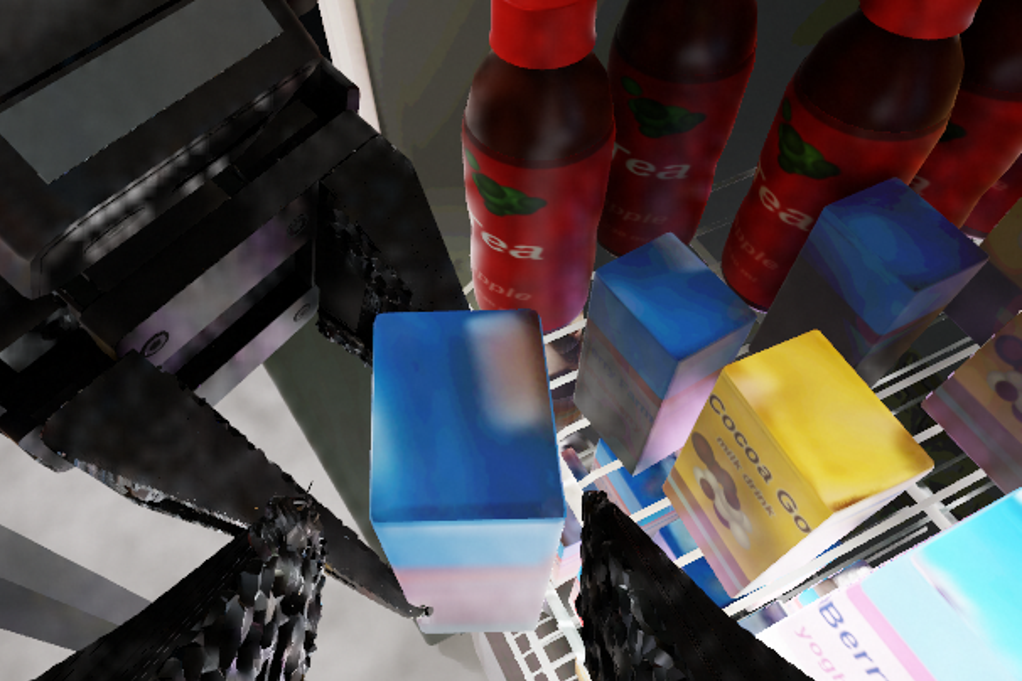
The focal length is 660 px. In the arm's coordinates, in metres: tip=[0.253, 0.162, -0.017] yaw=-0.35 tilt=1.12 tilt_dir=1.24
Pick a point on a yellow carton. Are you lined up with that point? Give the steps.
Yellow carton: pixel (818, 425)
Going straight down, the gripper lands at: (472, 628)
Error right in the image ≈ 0.087 m
Error up in the image ≈ 0.044 m
Image right, in the arm's axes = (cos(yaw), sin(yaw)) = (cos(-0.35), sin(-0.35)) = (0.939, -0.343)
Image up, in the arm's axes = (-sin(yaw), cos(yaw)) = (0.343, 0.939)
Move = error right × image right + error up × image up = 0.087 × (0.939, -0.343) + 0.044 × (0.343, 0.939) = (0.097, 0.011) m
Goal = tip + move = (0.253, 0.162) + (0.097, 0.011) = (0.350, 0.173) m
Distance to move = √(0.097² + 0.011²) = 0.098 m
Lined up (within 0.02 m)? 0.098 ≥ 0.02, so no
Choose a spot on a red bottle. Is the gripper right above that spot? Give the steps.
Red bottle: pixel (567, 149)
Going straight down, the gripper lands at: (472, 628)
Error right in the image ≈ 0.029 m
Error up in the image ≈ 0.133 m
Image right, in the arm's axes = (cos(yaw), sin(yaw)) = (cos(-0.35), sin(-0.35)) = (0.939, -0.343)
Image up, in the arm's axes = (-sin(yaw), cos(yaw)) = (0.343, 0.939)
Move = error right × image right + error up × image up = 0.029 × (0.939, -0.343) + 0.133 × (0.343, 0.939) = (0.073, 0.115) m
Goal = tip + move = (0.253, 0.162) + (0.073, 0.115) = (0.326, 0.277) m
Distance to move = √(0.073² + 0.115²) = 0.136 m
Lined up (within 0.02 m)? 0.136 ≥ 0.02, so no
